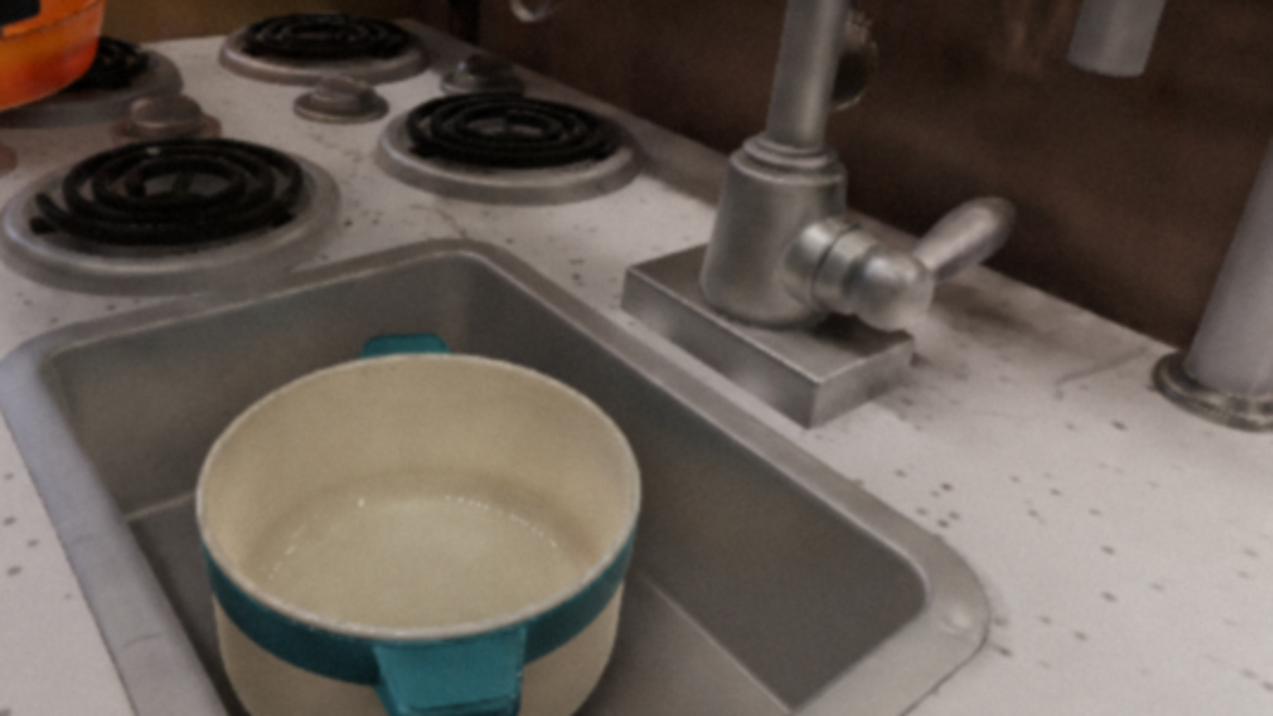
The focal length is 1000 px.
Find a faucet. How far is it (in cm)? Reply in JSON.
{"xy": [777, 199], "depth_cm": 31.0}
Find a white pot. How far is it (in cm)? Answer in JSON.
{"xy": [493, 514], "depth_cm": 35.3}
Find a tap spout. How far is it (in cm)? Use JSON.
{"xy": [1114, 8], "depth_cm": 24.8}
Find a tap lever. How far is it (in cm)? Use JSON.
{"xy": [968, 242], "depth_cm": 31.6}
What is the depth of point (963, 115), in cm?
41.9
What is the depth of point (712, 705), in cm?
29.3
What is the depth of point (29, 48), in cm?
45.5
